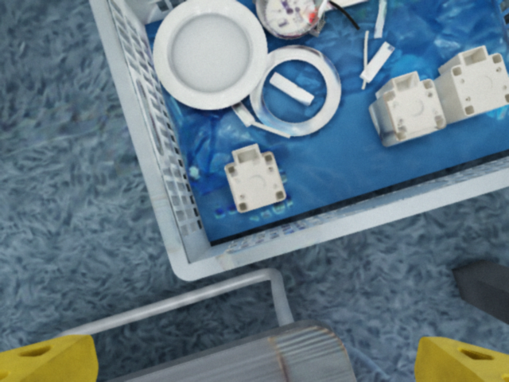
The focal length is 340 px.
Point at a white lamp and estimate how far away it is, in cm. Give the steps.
Location: (215, 57)
Edges: (164, 87), (266, 62)
Span in the image = sqrt((266 - 164)**2 + (87 - 62)**2) = 105 px
Real span ~ 13.5 cm
Depth = focal length * real span / span in the image = 340 * 13.5 / 105 = 43.7 cm
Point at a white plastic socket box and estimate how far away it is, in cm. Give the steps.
Location: (401, 121)
Edges: (395, 77), (414, 138)
Span in the image = sqrt((414 - 395)**2 + (138 - 77)**2) = 64 px
Real span ~ 7.5 cm
Depth = focal length * real span / span in the image = 340 * 7.5 / 64 = 39.8 cm
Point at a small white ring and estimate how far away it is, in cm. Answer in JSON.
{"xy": [328, 76], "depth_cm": 44.7}
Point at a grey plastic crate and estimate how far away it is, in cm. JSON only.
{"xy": [117, 17], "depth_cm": 36.8}
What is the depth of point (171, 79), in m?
0.438
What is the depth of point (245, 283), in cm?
45.5
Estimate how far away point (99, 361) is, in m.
0.467
